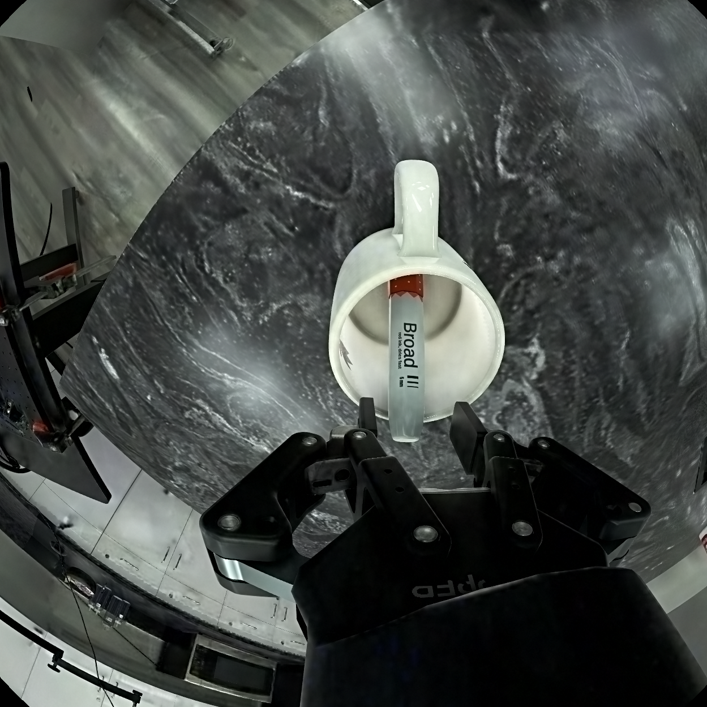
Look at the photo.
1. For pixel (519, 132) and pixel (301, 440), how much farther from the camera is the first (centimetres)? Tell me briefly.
The extra depth of pixel (519, 132) over pixel (301, 440) is 7.1 centimeters.
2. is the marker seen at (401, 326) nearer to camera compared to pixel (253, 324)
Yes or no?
yes
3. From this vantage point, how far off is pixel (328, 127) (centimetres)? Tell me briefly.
Judging by eye, pixel (328, 127) is 19.6 centimeters from the camera.
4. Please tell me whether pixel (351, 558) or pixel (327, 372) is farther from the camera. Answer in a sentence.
Comparing how far pixel (351, 558) and pixel (327, 372) are from the camera, the farther is pixel (327, 372).
